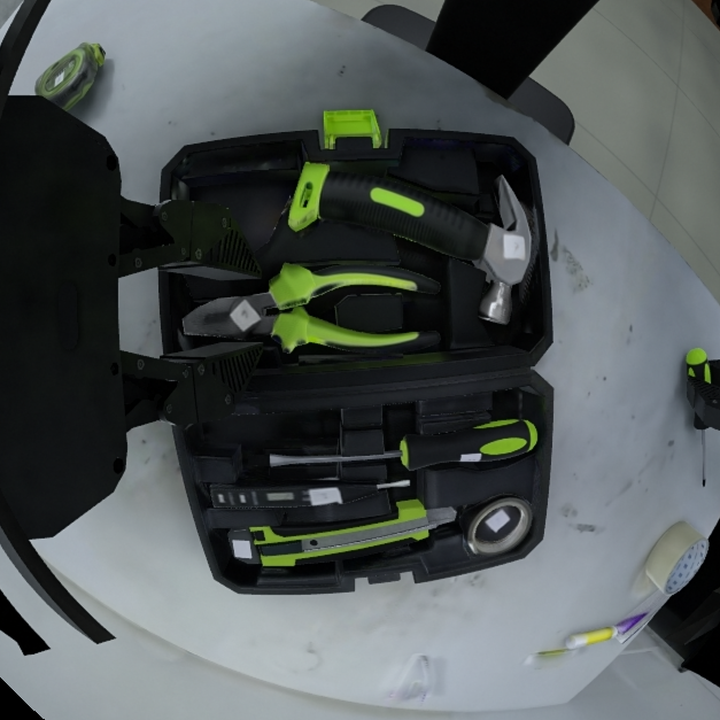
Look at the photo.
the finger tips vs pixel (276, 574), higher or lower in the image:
Higher
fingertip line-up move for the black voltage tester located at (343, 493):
Right: 5.7 centimetres; down: 11.3 centimetres
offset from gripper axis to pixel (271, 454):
Right: 1.1 centimetres; down: 9.0 centimetres
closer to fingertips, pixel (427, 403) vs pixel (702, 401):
Pixel (427, 403)
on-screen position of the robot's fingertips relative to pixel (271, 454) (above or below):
Above
